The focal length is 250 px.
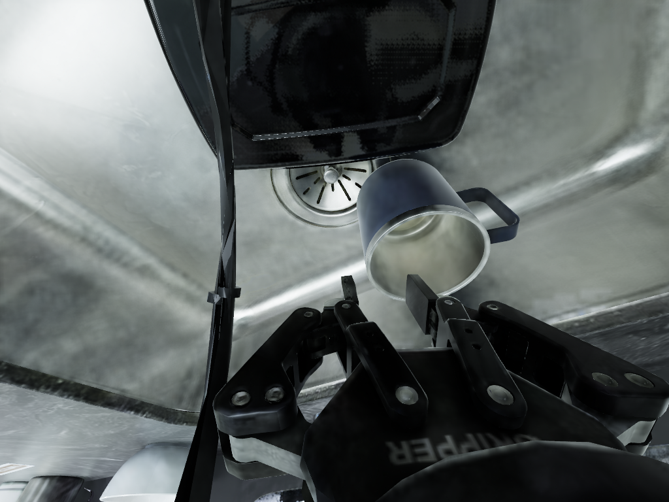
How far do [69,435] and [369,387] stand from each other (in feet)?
1.38

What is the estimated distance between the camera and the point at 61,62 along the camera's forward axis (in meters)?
0.18

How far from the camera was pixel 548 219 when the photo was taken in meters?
0.25

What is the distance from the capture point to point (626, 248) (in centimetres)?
20.0

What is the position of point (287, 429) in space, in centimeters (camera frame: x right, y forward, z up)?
(-1.4, 7.4, -5.3)

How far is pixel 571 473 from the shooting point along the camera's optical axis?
33mm

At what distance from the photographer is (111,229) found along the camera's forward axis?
10.74 inches

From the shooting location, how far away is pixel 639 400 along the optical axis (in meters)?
0.07

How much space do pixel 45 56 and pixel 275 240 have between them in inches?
8.55

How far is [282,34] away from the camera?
139 mm

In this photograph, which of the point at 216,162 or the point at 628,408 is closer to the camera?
the point at 628,408

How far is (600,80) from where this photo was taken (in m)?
0.20

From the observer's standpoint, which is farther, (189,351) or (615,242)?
(189,351)

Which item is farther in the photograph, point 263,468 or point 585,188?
point 585,188

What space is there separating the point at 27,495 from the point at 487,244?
0.81 meters

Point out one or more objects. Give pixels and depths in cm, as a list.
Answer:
- blue mug (417, 230): 27.0 cm

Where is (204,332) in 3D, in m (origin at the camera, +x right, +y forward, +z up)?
(-0.178, 0.346, -0.111)

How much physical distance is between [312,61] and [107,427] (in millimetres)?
408
